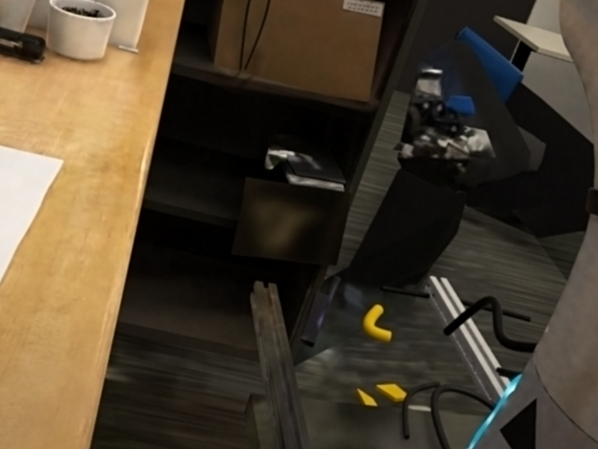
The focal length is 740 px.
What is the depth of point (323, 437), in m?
0.680
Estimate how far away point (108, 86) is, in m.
0.858
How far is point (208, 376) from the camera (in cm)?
198.1
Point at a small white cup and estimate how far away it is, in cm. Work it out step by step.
Position in the image: (83, 25)
Opposite edges: (48, 21), (108, 36)
Apparent size = √((108 - 48)² + (36 - 21)²) = 62 px
Actual size ≈ 7.4 cm
Depth = focal length × actual size / apparent size = 740 × 7.4 / 62 = 88.3 cm
